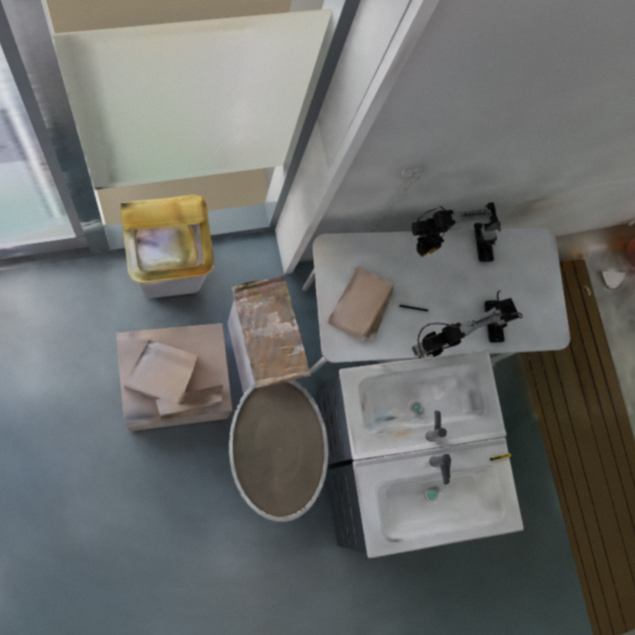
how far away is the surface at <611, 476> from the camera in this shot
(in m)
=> 4.67
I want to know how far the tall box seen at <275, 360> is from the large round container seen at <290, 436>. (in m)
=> 0.39
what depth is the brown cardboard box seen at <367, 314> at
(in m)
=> 3.59
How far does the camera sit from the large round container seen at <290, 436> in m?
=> 3.74
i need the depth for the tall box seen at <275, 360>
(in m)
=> 3.62
